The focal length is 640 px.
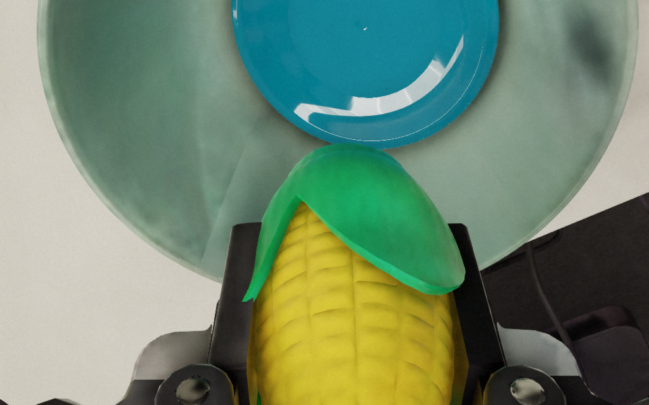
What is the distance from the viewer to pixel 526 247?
452 mm

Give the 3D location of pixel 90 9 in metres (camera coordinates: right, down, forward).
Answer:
(-0.068, -0.056, 0.185)

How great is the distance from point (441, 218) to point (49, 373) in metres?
0.351

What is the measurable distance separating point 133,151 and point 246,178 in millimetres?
49

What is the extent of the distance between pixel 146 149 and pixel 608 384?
0.414 meters

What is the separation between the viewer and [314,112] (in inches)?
10.17

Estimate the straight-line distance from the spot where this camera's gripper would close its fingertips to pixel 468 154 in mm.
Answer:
117

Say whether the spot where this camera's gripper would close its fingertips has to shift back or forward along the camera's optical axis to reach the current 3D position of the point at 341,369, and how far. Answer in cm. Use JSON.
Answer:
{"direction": "back", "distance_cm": 4.2}

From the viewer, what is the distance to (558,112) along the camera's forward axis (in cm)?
20.8

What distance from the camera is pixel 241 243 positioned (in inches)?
4.90

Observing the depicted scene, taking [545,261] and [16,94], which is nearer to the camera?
[16,94]

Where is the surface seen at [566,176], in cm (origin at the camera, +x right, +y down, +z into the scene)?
(7.8, -0.8, 20.4)

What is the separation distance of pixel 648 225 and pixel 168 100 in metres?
1.322

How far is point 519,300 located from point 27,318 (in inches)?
50.13

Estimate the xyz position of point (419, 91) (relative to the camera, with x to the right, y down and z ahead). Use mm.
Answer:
(36, -43, 244)

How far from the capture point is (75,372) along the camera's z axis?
397mm

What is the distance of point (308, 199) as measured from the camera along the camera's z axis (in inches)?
4.75

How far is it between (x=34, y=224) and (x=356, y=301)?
10.52 inches

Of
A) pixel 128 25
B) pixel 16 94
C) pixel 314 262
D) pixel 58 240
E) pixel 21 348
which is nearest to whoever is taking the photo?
pixel 314 262

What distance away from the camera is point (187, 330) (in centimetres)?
37.3

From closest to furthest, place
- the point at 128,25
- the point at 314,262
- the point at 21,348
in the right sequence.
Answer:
the point at 314,262
the point at 128,25
the point at 21,348

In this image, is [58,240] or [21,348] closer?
[58,240]

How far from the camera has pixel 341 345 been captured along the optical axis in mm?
99

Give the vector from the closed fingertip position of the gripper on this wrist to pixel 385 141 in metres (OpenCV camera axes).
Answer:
(0.019, -0.036, 0.115)

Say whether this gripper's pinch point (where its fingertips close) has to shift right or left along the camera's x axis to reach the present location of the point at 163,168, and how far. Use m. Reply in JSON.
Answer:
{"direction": "left", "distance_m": 0.063}

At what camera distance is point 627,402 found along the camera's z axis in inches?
19.63

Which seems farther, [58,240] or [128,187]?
[58,240]
